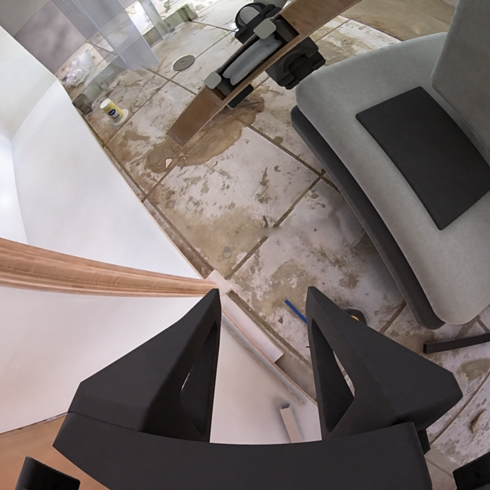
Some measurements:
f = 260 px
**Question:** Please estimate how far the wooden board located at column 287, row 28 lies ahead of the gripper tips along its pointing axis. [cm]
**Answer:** 2.5 centimetres.

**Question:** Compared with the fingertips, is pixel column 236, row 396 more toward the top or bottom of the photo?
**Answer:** Bottom.

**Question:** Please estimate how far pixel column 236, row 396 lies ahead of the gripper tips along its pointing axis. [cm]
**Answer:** 11.5 centimetres.

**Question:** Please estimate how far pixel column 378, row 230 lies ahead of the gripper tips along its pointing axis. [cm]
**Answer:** 24.5 centimetres.

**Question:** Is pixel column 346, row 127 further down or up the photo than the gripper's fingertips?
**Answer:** Up.

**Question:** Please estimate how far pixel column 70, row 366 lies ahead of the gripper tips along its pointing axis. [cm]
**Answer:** 2.8 centimetres.

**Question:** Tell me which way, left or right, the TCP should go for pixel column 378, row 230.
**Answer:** Right.

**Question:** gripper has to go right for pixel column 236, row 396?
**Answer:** No.

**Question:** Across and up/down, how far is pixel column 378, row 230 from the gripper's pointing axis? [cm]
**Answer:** Right by 19.0 centimetres, then down by 9.1 centimetres.

